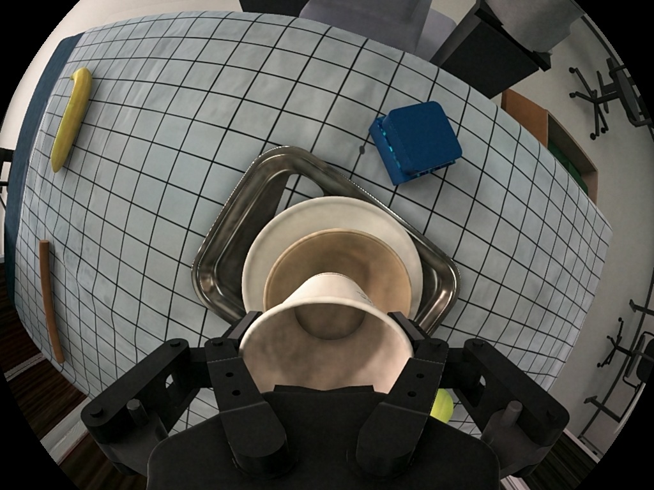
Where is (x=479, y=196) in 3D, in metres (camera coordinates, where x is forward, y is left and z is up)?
(0.242, -0.182, 0.058)

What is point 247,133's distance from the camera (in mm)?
223

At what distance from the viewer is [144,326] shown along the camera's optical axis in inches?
9.37

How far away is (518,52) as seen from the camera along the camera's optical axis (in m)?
0.223

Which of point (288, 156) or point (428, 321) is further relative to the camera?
point (428, 321)

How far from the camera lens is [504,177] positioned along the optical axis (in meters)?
0.240

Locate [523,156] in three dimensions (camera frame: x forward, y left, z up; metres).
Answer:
(0.237, -0.271, 0.122)

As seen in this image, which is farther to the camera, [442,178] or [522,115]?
[522,115]

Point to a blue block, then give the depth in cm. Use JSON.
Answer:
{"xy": [403, 148], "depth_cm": 17.9}

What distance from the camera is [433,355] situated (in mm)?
77

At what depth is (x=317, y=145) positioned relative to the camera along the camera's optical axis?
0.226 meters

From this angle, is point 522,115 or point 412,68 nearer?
point 412,68

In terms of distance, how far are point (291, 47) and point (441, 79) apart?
7.20 inches

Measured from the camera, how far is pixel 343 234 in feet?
0.627

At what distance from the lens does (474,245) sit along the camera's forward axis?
24.8 cm

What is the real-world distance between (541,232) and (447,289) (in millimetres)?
194

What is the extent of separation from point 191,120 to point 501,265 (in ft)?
1.369

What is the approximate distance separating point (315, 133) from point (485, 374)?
23.6 cm
